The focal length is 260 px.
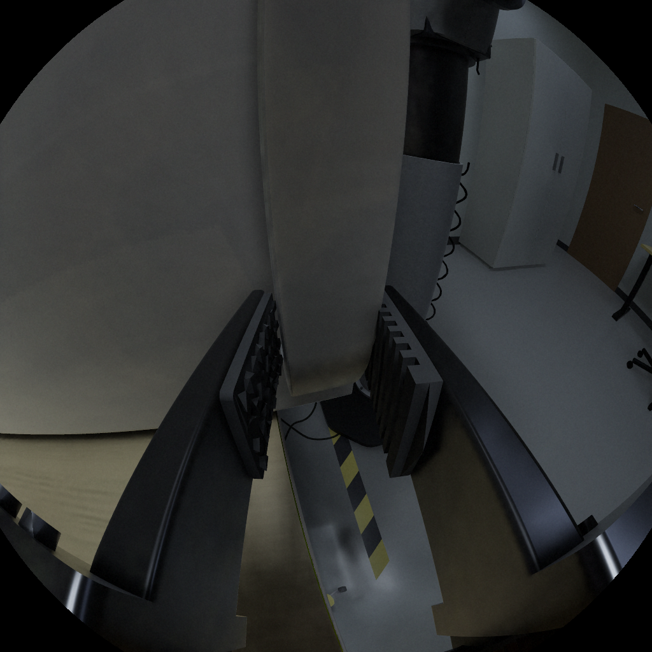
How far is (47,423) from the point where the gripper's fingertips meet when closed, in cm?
18.7

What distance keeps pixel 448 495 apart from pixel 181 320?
0.09 metres

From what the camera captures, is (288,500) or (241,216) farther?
(288,500)

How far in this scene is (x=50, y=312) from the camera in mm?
58

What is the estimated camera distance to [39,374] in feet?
0.23

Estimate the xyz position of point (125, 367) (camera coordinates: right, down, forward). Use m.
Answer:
(-0.082, 0.017, 0.086)

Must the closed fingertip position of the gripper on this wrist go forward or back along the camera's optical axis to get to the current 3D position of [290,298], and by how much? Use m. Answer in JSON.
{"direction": "back", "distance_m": 0.026}

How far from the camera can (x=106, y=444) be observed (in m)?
0.12

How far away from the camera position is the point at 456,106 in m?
0.33

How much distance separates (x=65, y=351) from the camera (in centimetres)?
7.0

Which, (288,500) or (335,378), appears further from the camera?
(288,500)

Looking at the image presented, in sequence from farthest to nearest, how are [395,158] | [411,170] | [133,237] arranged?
1. [411,170]
2. [133,237]
3. [395,158]

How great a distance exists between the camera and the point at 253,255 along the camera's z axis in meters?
0.07

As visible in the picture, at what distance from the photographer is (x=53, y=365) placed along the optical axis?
0.235ft

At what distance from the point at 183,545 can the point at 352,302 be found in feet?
0.15

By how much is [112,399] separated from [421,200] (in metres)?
0.55

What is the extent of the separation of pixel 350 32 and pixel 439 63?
538mm

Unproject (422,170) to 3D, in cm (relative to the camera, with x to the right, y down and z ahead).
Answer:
(18.5, -29.7, 42.3)

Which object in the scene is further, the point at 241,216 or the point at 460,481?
the point at 241,216

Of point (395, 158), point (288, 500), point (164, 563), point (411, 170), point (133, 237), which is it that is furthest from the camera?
point (411, 170)

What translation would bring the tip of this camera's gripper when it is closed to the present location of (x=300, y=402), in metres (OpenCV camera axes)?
(-0.012, 0.039, 0.062)

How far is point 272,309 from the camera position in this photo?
2.49 inches

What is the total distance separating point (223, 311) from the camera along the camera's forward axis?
0.08m

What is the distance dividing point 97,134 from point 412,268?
601 mm

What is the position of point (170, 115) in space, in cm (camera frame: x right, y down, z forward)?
(-3.7, -5.0, 4.1)

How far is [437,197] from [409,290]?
0.24 metres

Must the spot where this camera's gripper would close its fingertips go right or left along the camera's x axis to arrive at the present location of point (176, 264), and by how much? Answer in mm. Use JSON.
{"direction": "left", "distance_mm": 44}
